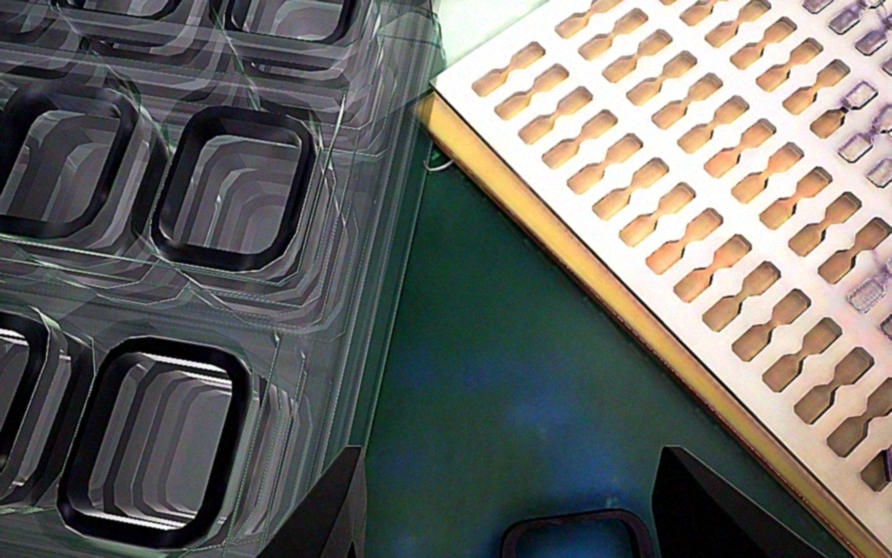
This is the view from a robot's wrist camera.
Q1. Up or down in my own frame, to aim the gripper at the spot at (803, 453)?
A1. down

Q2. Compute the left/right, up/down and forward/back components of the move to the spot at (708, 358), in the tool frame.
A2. right by 0.084 m, down by 0.059 m, forward by 0.111 m

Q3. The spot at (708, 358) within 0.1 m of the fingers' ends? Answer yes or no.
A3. no

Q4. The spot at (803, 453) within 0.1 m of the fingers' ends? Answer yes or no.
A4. no

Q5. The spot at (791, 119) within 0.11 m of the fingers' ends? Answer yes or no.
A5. no

